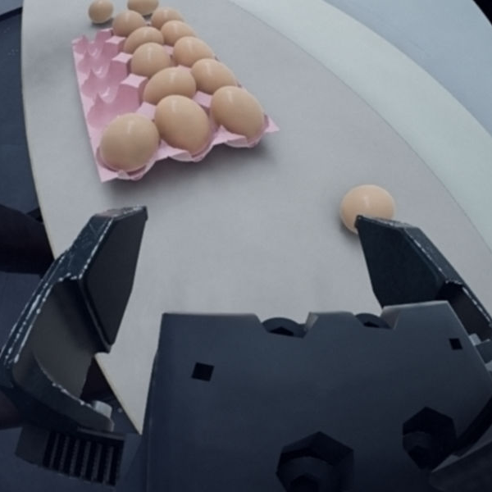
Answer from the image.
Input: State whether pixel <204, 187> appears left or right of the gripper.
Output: To center on pixel <204, 187>, the arm must translate left.
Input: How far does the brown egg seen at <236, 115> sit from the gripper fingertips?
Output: The gap between the jaw tips and the brown egg seen at <236, 115> is about 123 mm.
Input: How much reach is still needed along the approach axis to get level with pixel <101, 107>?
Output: In the gripper's forward direction, the gap from the tips to pixel <101, 107> measures 150 mm.
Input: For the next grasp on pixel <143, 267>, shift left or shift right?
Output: The side of the gripper that pixel <143, 267> is on is the left.
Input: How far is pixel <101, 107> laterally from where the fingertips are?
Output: The side-to-side move that centers the gripper on pixel <101, 107> is 121 mm left.
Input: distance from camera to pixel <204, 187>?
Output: The distance between the lens and pixel <204, 187> is 217 mm.
